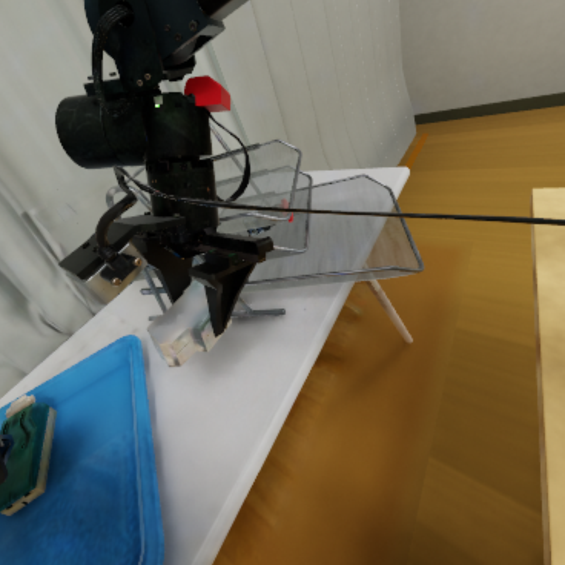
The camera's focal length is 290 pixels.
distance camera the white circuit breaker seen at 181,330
I'd estimate 25.1 cm.

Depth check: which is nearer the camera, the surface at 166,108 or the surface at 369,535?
That's the surface at 166,108.

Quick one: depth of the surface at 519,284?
124.5 cm.

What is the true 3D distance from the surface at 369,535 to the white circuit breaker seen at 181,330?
~87.8 cm

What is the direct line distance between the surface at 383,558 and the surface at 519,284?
~99.7 cm

